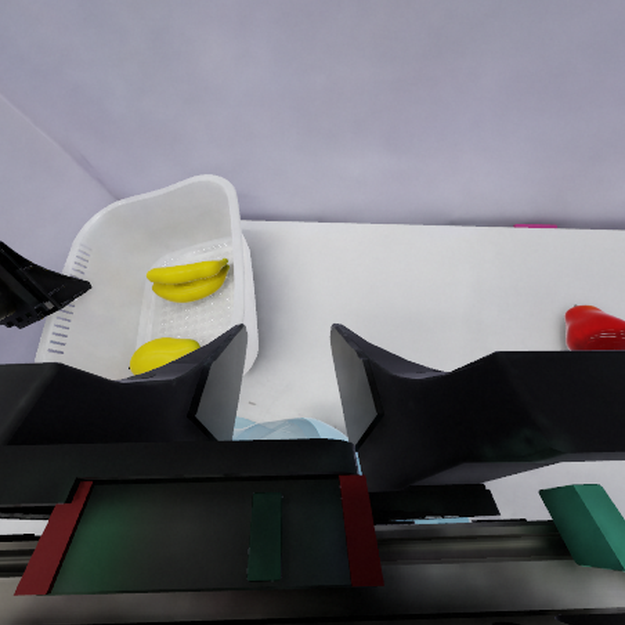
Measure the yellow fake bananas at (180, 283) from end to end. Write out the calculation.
Physical size ≈ 14.9 cm
Endpoints: (152, 288), (226, 277)
Apparent size = √((226 − 152)² + (288 − 277)²) = 75 px
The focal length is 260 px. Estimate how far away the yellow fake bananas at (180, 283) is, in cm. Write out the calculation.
Depth = focal length × physical size ÷ apparent size = 260 × 14.9 ÷ 75 = 51.7 cm
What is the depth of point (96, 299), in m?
0.419
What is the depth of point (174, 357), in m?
0.392
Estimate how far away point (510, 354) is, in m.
0.035
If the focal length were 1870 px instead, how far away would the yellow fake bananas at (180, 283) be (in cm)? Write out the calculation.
Depth = focal length × physical size ÷ apparent size = 1870 × 14.9 ÷ 75 = 371.5 cm
